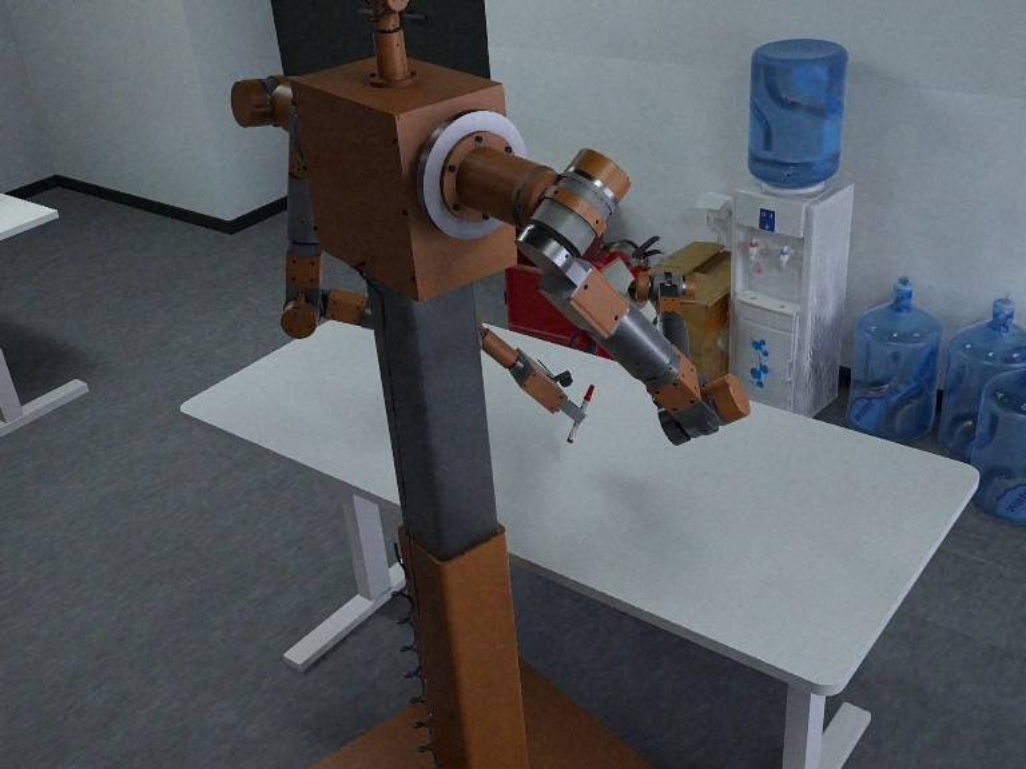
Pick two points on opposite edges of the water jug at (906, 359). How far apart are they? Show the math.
Physical size ≈ 26.1 cm
Edge pixels: (852, 354), (940, 363)
Size in pixels = √((940 - 852)² + (363 - 354)²) = 88 px
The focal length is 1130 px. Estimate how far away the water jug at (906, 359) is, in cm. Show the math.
Distance from the camera = focal length × physical size / size in pixels = 1130 × 26.1 / 88 = 335.1 cm
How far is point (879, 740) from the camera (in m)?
2.599
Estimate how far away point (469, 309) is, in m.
1.677
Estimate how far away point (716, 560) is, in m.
2.030
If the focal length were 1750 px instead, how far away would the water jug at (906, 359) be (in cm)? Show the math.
Distance from the camera = focal length × physical size / size in pixels = 1750 × 26.1 / 88 = 519.0 cm
